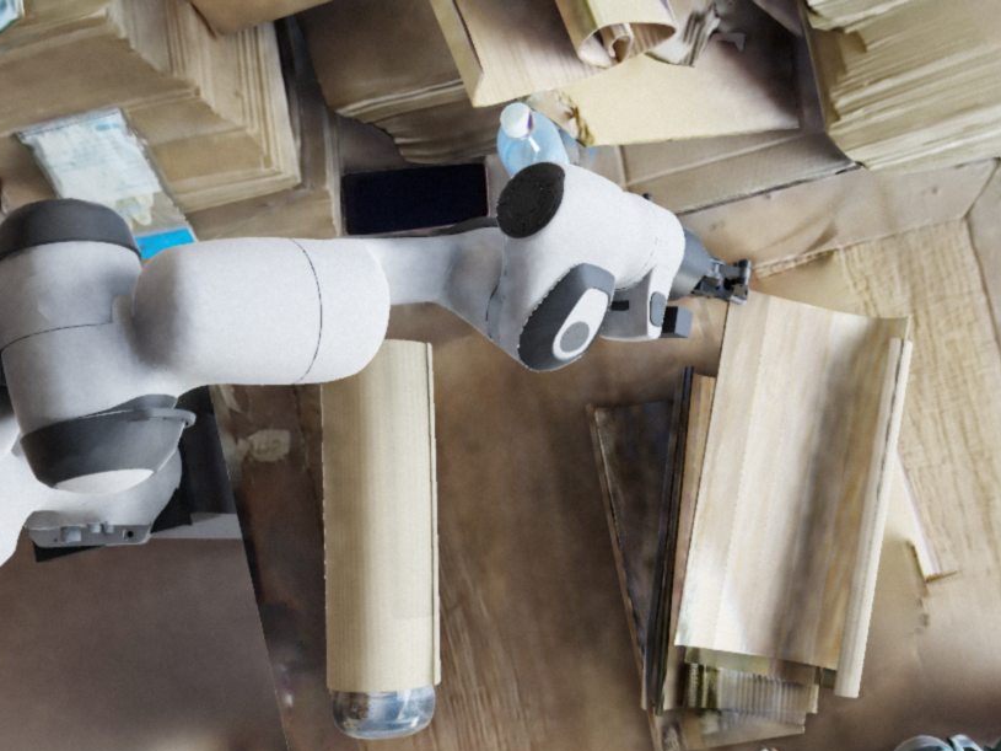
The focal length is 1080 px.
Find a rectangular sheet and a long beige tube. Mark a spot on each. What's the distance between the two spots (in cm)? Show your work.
Rectangular sheet: at (789, 483), depth ~ 118.8 cm
Long beige tube: at (383, 703), depth ~ 117.6 cm
Gap in the image plane ~ 50.6 cm
Depth gap = 118.8 - 117.6 = 1.2 cm
Straight-line distance = sqrt(gap in the image plane**2 + depth gap**2) = sqrt(50.6**2 + 1.2**2) = 50.6 cm
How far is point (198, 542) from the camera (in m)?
2.029
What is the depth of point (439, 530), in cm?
130.2
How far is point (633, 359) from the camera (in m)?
1.277
